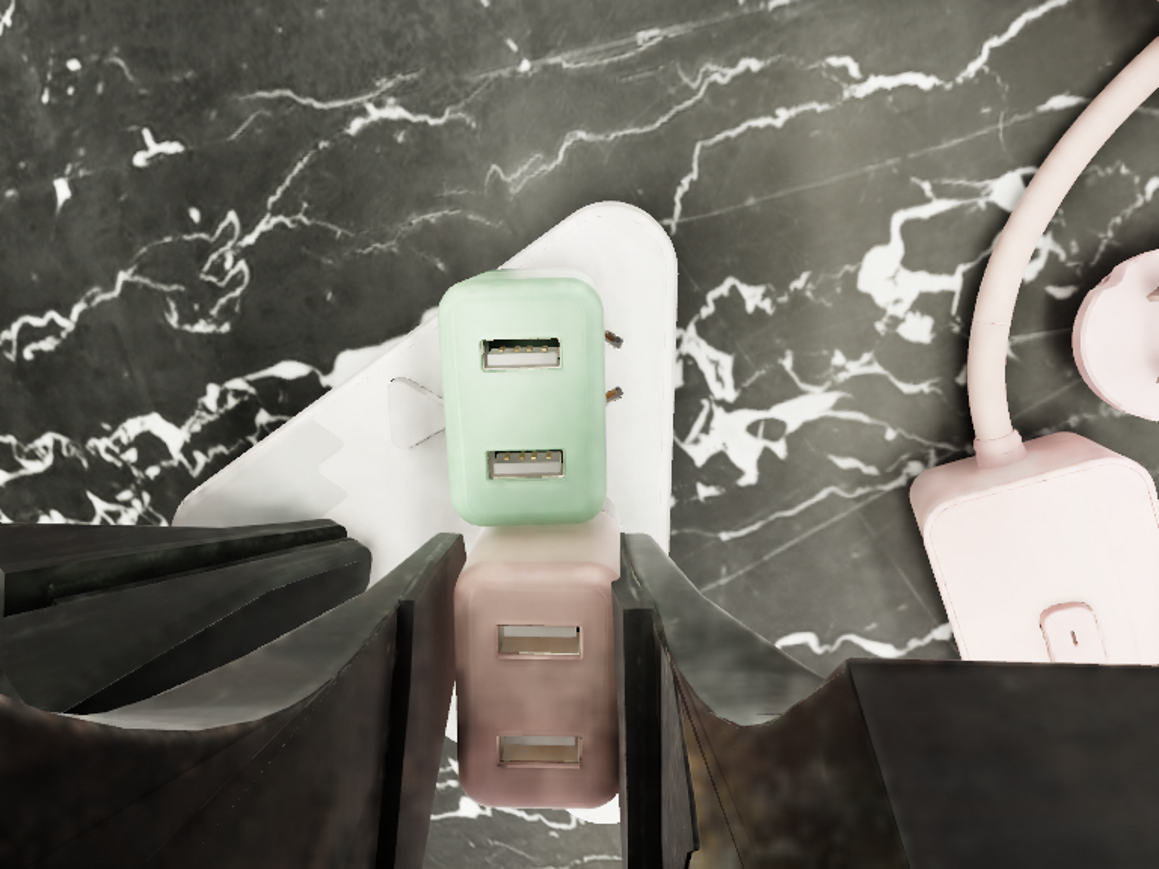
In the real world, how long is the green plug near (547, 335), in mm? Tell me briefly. Looks like 42mm.
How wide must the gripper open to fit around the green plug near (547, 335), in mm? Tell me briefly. Approximately 26mm.
